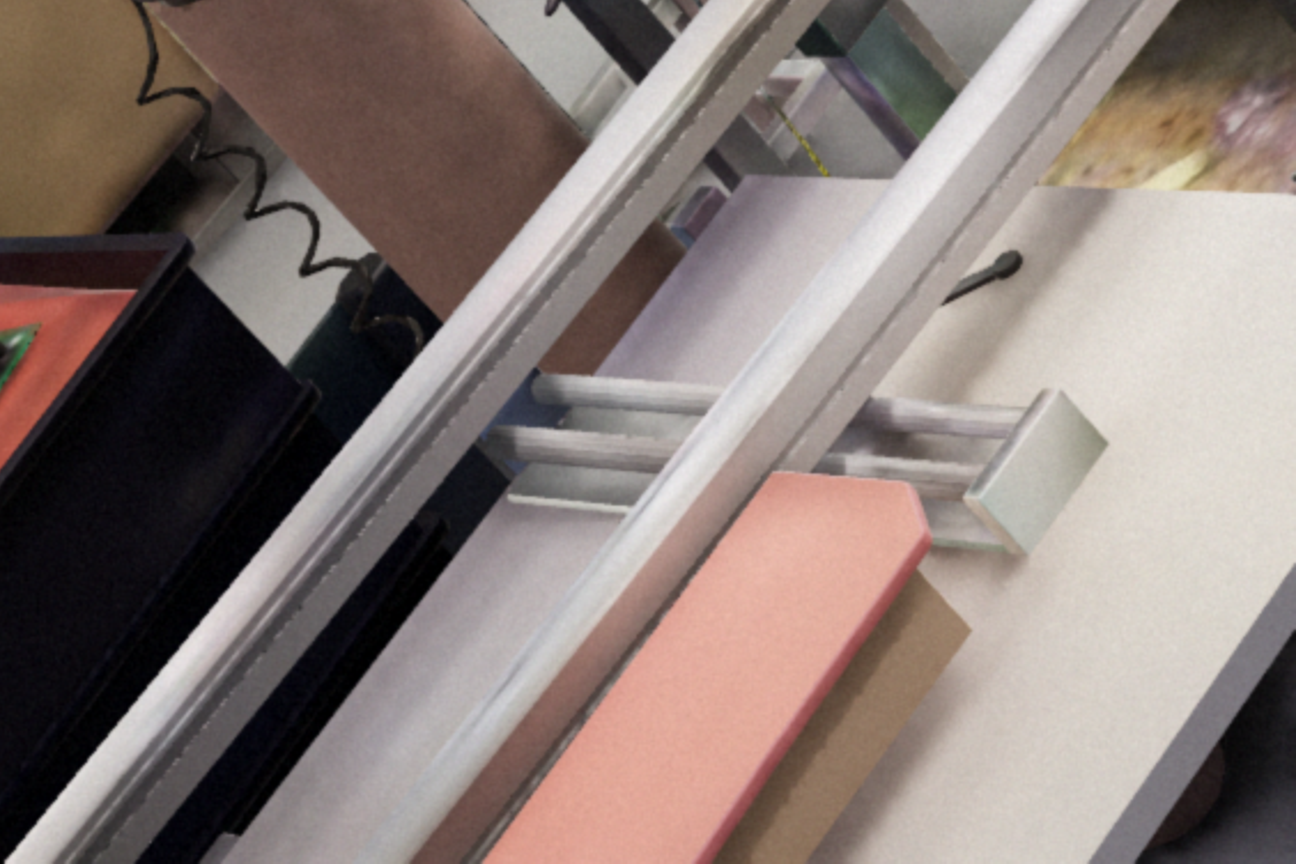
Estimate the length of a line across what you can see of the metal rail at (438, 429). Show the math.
Real size ≈ 6.1 cm
Endpoints: (390, 390), (466, 452)
Apparent size = √((466 - 390)² + (452 - 390)²) = 98 px
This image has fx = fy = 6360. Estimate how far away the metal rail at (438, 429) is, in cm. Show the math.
Distance from the camera = focal length · real size / apparent size = 6360 · 6.1 / 98 = 395.9 cm
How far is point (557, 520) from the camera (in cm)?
378.9
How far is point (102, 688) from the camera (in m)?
4.475
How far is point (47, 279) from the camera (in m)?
4.704
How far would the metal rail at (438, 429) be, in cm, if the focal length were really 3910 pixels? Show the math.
Distance from the camera = focal length · real size / apparent size = 3910 · 6.1 / 98 = 243.4 cm
